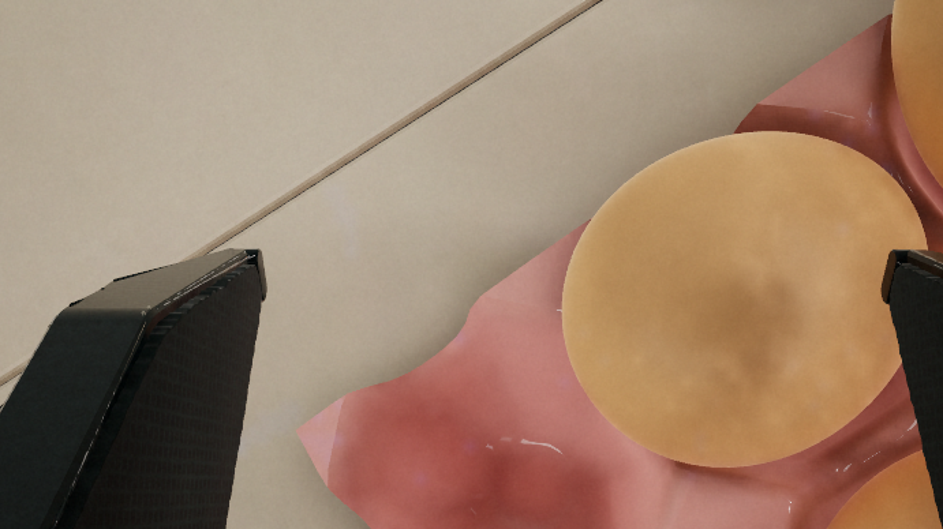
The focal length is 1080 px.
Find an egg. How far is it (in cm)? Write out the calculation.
Pixel: (725, 237)
Edge pixels: (699, 466), (776, 130)
Apparent span = √((776 - 699)² + (466 - 130)²) = 345 px
True span ≈ 4.3 cm
Depth = focal length · true span / apparent span = 1080 · 4.3 / 345 = 13.5 cm
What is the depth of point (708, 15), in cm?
20.0
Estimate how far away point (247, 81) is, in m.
0.22
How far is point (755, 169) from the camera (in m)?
0.13
